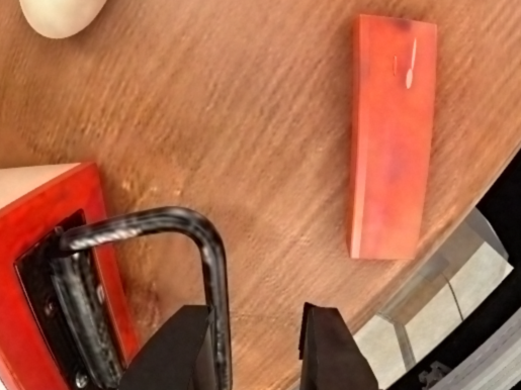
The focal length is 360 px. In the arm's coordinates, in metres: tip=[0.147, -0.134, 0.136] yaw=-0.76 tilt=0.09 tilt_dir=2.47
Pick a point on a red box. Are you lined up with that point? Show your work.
Red box: at (403, 97)
Where the gripper would land: (272, 245)
Error right in the picture ≈ 0.046 m
Error up in the picture ≈ 0.067 m
Picture right, in the arm's axes = (cos(yaw), sin(yaw)) = (cos(-0.76), sin(-0.76)) = (0.725, -0.689)
Picture up, in the arm's axes = (-sin(yaw), cos(yaw)) = (0.689, 0.725)
Move = error right × picture right + error up × picture up = 0.046 × (0.725, -0.689) + 0.067 × (0.689, 0.725) = (0.080, 0.017) m
Target = tip + move = (0.147, -0.134) + (0.080, 0.017) = (0.227, -0.117) m
Distance to move = √(0.080² + 0.017²) = 0.082 m
Lined up (within 0.02 m)? 0.082 ≥ 0.02, so no
